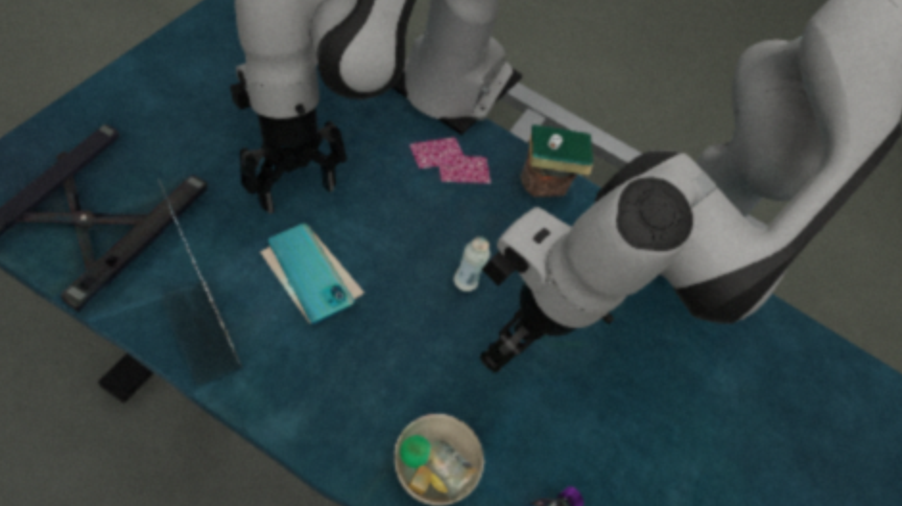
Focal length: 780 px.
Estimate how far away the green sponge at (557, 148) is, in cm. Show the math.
True span ~ 10.5 cm
Endpoints: (530, 144), (592, 154)
Apparent span = sqrt((592 - 530)**2 + (154 - 144)**2) = 63 px
Distance = focal length * true span / apparent span = 780 * 10.5 / 63 = 130.0 cm
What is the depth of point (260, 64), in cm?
94.6
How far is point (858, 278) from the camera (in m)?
2.368
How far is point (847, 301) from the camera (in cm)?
230.6
